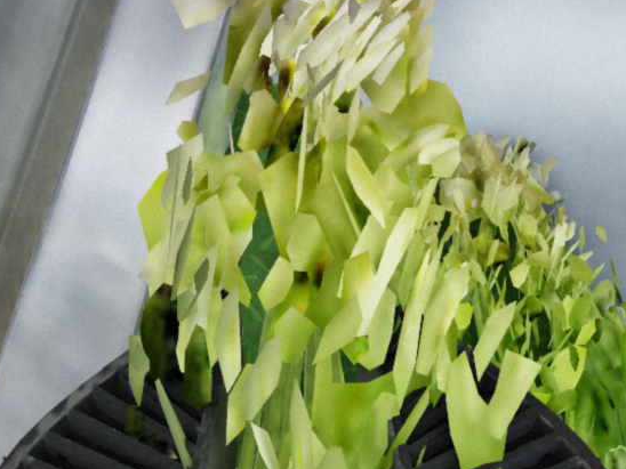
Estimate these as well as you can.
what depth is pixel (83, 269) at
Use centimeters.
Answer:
Seen from the camera, pixel (83, 269) lies at a depth of 14.8 cm.
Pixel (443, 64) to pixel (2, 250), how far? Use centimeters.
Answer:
Between pixel (443, 64) and pixel (2, 250), the distance is 19.3 cm.
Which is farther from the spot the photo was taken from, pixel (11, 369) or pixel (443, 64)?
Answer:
In this photo, of pixel (11, 369) and pixel (443, 64), the more distant one is pixel (443, 64).
